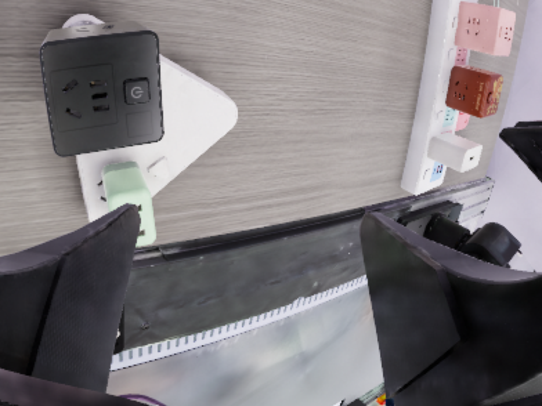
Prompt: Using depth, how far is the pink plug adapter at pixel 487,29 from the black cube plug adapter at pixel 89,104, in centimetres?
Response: 45.5 cm

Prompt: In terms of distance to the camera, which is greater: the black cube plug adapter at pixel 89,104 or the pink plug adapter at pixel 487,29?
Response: the pink plug adapter

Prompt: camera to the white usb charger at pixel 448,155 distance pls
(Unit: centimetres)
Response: 50.7 cm

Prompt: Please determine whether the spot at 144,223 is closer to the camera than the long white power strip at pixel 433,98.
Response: yes

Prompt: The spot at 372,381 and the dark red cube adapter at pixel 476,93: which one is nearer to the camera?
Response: the dark red cube adapter at pixel 476,93

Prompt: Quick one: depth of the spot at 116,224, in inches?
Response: 5.0 in

